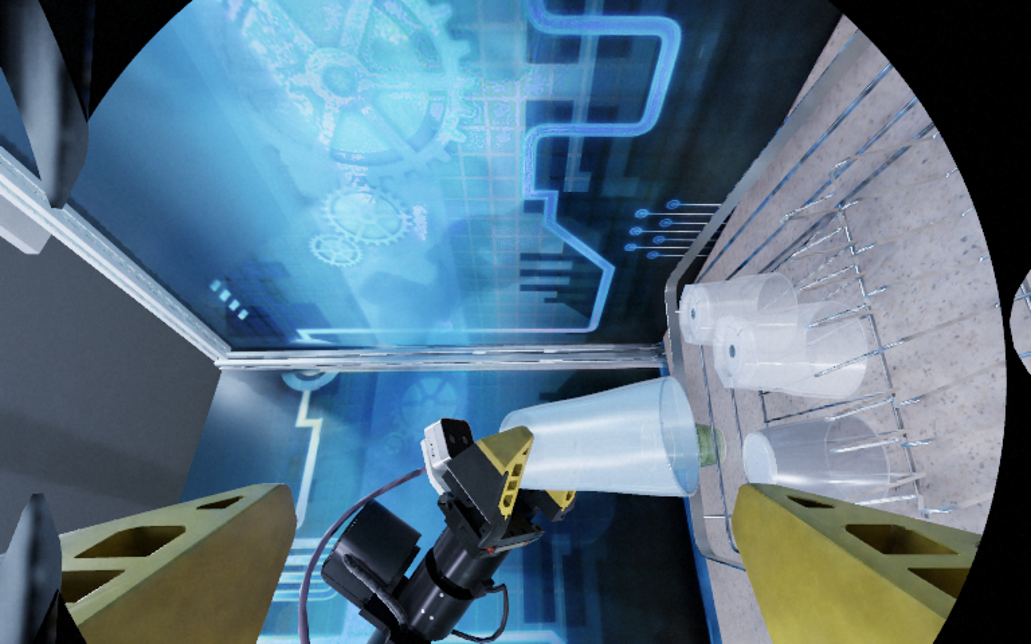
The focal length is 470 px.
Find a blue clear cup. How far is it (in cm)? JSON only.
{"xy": [662, 455], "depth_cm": 30.0}
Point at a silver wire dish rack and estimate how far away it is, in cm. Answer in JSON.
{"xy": [884, 167], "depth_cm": 35.1}
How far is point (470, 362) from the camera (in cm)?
100.2
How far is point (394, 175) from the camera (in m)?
0.609
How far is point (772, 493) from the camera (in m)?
0.090
